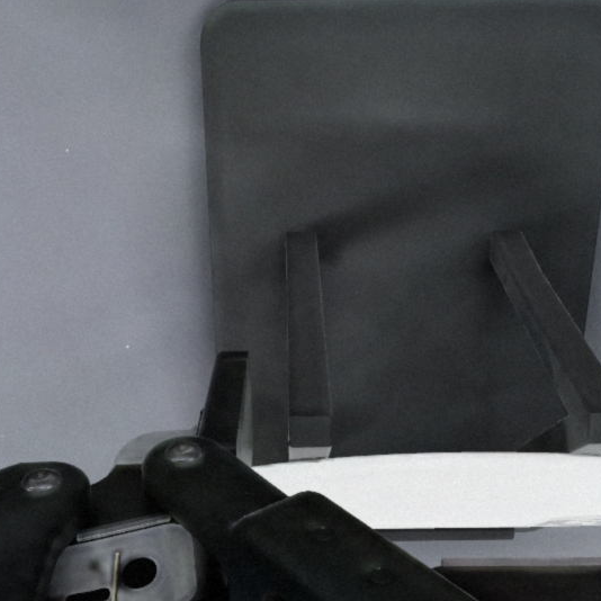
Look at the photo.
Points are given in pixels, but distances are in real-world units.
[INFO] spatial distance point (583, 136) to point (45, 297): 15 cm.
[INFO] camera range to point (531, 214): 21 cm.
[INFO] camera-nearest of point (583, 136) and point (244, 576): Point (244, 576).
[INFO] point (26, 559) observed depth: 9 cm.
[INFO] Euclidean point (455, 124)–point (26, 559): 15 cm.
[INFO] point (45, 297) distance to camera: 22 cm.
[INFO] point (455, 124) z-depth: 21 cm.
